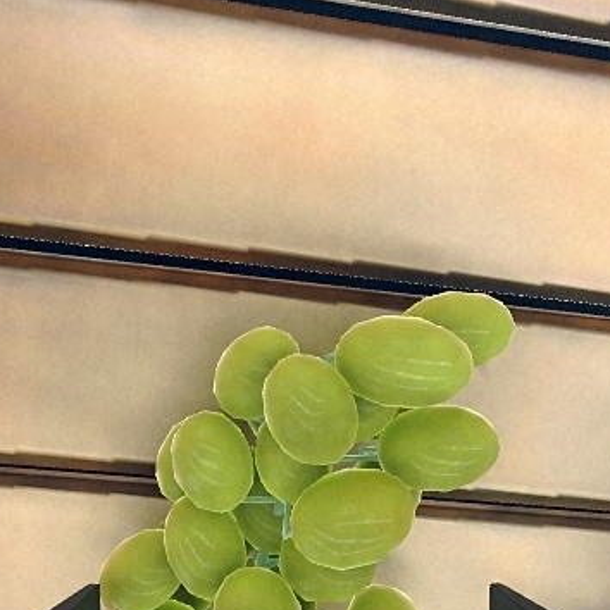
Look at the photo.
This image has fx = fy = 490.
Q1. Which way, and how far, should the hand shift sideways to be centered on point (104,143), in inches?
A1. left 2.0 in

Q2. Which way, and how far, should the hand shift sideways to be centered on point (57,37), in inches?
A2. left 2.3 in

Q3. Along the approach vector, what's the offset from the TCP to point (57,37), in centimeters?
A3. ~0.6 cm

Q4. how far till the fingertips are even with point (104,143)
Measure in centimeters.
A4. ~1.1 cm

